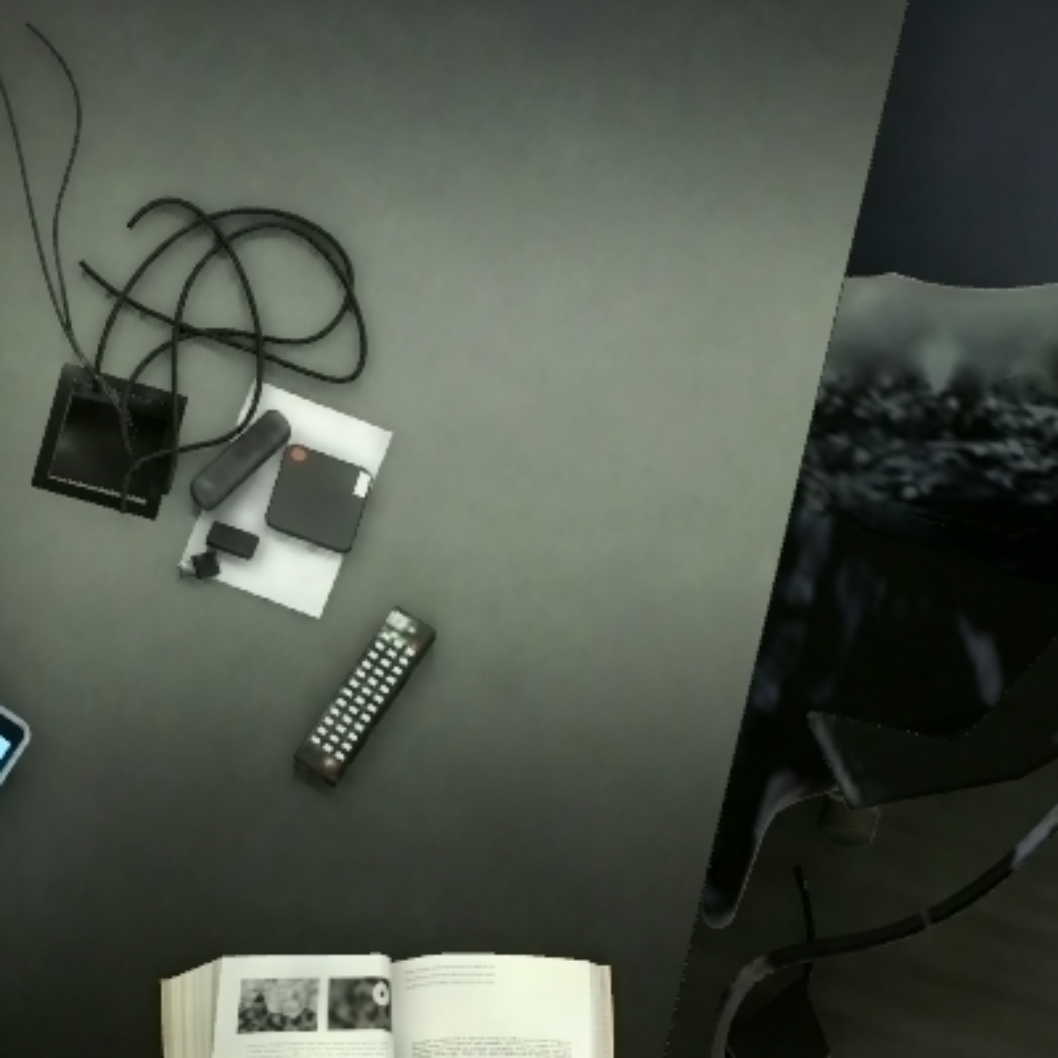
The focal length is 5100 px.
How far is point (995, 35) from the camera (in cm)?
515.0
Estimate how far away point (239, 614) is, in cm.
458.2
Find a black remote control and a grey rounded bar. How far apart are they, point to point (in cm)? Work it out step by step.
Black remote control: at (403, 644), depth ≈ 456.1 cm
Grey rounded bar: at (260, 445), depth ≈ 462.1 cm
Offset across the image ≈ 22.1 cm
Depth offset = 462.1 − 456.1 = 6.0 cm
Straight-line distance = √(offset across the image² + depth offset²) = √(22.1² + 6.0²) = 22.9 cm
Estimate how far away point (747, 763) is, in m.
4.869
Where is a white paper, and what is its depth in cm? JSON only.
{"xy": [273, 567], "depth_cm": 459.8}
